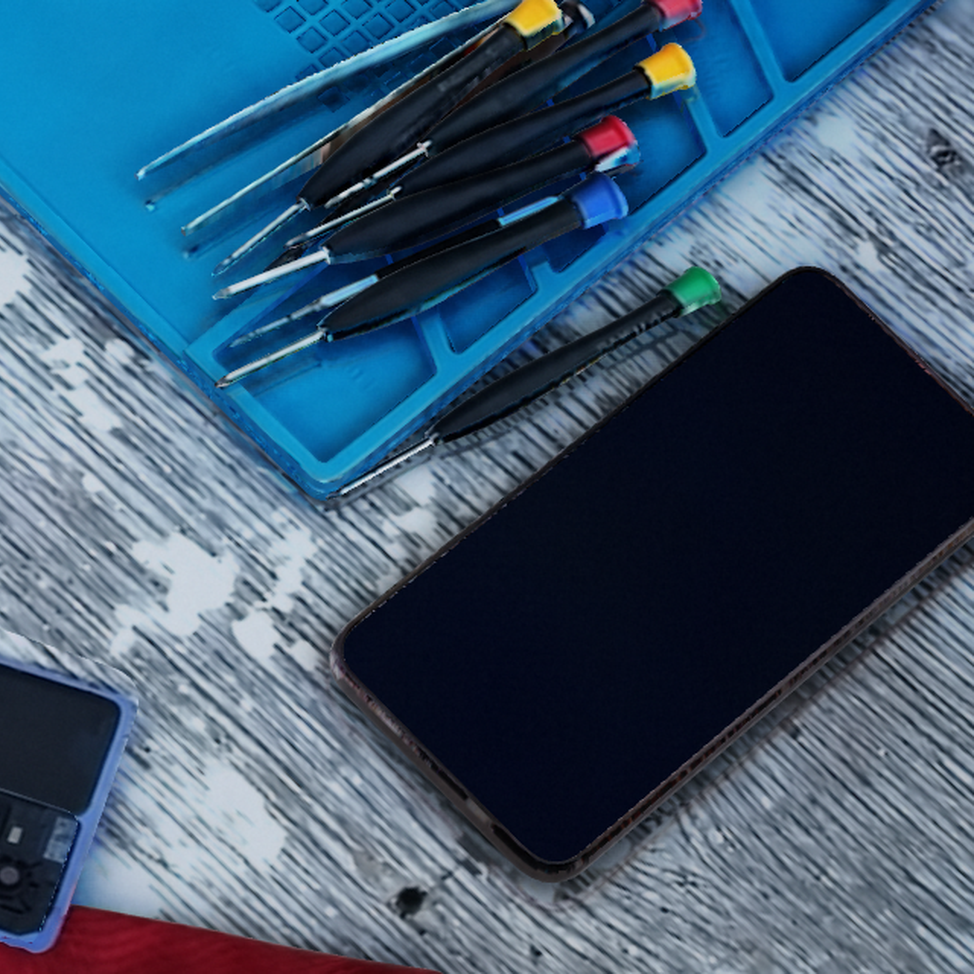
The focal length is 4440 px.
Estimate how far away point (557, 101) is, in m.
1.139
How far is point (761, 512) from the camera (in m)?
1.088
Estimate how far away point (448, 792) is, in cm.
105.1
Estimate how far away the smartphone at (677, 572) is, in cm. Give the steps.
Real span: about 8.3 cm
Endpoints: (567, 444), (785, 698)
Span in the image = sqrt((785 - 567)^2 + (698 - 444)^2) = 335 px
Depth = focal length * real span / span in the image = 4440 * 8.3 / 335 = 110.0 cm
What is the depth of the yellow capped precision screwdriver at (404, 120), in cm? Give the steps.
Real span: about 11.5 cm
Endpoints: (213, 269), (556, 4)
Span in the image = sqrt((556 - 213)^2 + (269 - 4)^2) = 433 px
Depth = focal length * real span / span in the image = 4440 * 11.5 / 433 = 117.9 cm
